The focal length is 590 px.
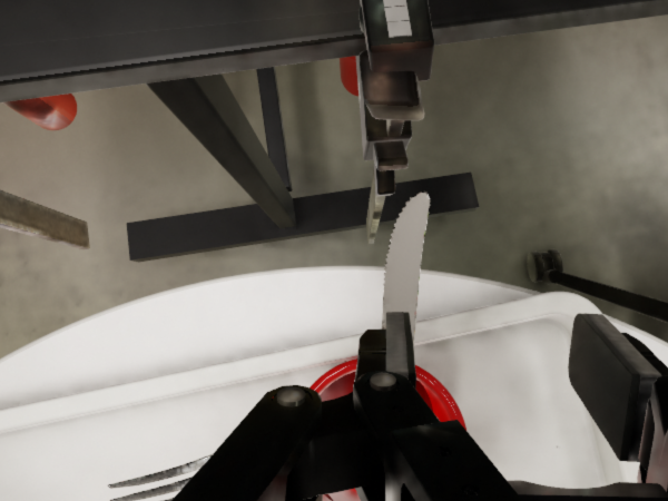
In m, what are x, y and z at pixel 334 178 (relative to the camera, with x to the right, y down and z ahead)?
(0.002, -0.138, 1.137)

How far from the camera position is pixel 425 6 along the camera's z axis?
0.477 feet

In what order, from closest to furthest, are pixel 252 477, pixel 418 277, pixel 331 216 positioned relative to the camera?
pixel 252 477, pixel 418 277, pixel 331 216

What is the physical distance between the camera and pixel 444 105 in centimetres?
114.4

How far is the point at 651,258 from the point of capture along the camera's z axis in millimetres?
1100

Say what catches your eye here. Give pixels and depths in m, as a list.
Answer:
- fork [137,480]: 0.248 m
- knife [415,224]: 0.241 m

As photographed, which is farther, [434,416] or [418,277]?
[418,277]

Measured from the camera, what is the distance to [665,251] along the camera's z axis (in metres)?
1.101

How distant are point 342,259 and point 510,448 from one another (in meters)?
0.767

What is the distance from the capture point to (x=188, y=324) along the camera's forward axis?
38.8cm

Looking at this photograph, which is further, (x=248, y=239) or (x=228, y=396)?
(x=248, y=239)

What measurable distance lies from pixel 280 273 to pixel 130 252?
0.709 metres

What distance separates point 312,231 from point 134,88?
0.475 metres

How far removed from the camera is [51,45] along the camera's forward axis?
19.3 centimetres

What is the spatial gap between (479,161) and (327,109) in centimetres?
31.2

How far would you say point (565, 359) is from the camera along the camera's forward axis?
1.220ft

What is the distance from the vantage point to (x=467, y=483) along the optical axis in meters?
0.083

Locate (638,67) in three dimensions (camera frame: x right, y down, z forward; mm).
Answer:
(602, -362, 1138)
